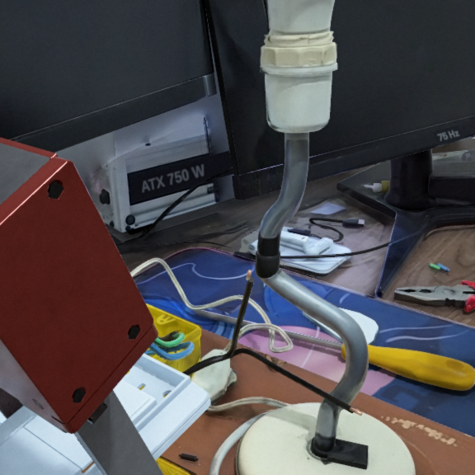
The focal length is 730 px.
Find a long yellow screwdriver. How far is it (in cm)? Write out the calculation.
Pixel: (459, 378)
Edges: (417, 380), (423, 352)
Apparent span = √((423 - 417)² + (380 - 352)²) = 29 px
True span ≈ 2.3 cm
Depth = focal length · true span / apparent span = 730 · 2.3 / 29 = 57.9 cm
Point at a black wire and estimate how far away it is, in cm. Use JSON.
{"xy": [351, 409], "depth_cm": 44.2}
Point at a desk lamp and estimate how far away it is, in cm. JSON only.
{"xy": [304, 63], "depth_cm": 36.9}
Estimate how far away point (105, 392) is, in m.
0.222
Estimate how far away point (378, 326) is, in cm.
66.3
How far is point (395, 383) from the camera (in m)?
0.584
